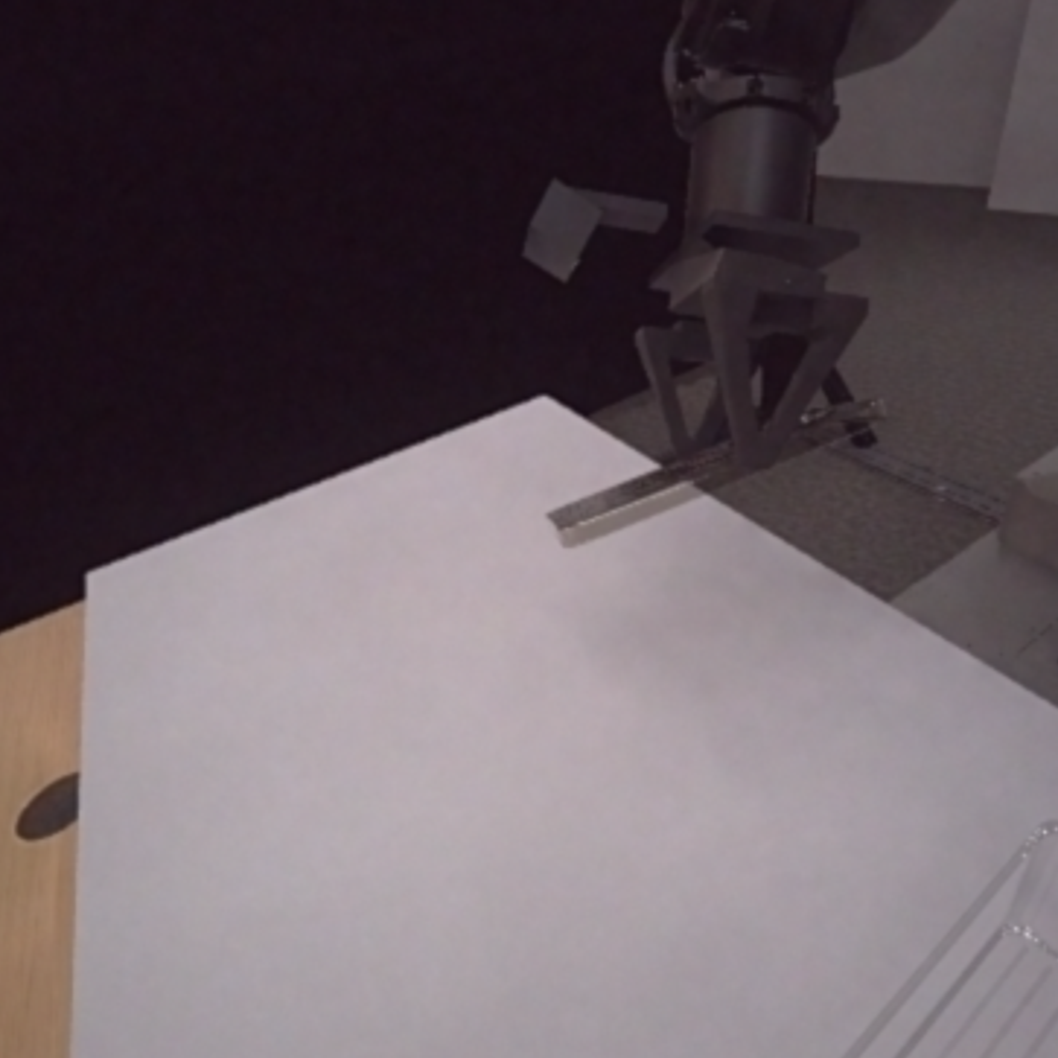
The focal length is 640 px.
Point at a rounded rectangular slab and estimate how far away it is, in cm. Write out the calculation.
Position in the image: (668, 494)
Opposite edges: (554, 533), (737, 460)
Apparent span = √((737 - 554)² + (533 - 460)²) = 197 px
Physical span ≈ 8.7 cm
Distance from the camera = focal length · physical span / apparent span = 640 · 8.7 / 197 = 28.3 cm
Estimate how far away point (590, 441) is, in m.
0.67
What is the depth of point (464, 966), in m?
0.29
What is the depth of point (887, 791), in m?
0.33
